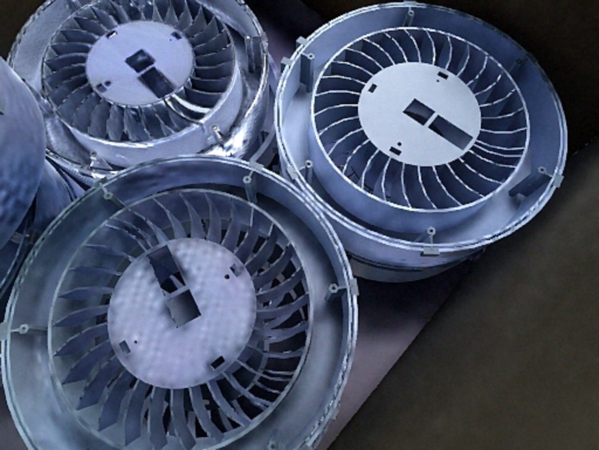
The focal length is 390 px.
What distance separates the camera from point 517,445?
0.087 metres

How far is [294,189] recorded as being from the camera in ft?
0.642

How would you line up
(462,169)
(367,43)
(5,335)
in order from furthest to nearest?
(367,43) → (462,169) → (5,335)

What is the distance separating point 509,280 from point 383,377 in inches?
4.31

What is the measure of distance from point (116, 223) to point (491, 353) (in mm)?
177

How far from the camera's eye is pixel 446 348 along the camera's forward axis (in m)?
0.184

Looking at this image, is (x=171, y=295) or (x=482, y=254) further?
(x=482, y=254)

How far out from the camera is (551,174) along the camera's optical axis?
7.96 inches

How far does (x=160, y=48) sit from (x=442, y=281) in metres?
0.243

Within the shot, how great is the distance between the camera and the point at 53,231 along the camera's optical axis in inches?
7.37

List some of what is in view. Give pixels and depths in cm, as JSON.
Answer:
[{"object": "round housing", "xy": [69, 288], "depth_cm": 18.5}]

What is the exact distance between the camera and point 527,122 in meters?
0.210

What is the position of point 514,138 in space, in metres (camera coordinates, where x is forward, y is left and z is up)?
(0.216, -0.120, 0.048)

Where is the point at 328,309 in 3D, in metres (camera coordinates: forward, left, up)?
(0.204, -0.015, -0.045)

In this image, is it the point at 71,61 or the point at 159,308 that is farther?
the point at 71,61

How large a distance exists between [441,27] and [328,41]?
0.243 ft

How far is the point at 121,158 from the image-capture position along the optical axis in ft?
0.793

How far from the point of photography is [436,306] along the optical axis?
10.38 inches
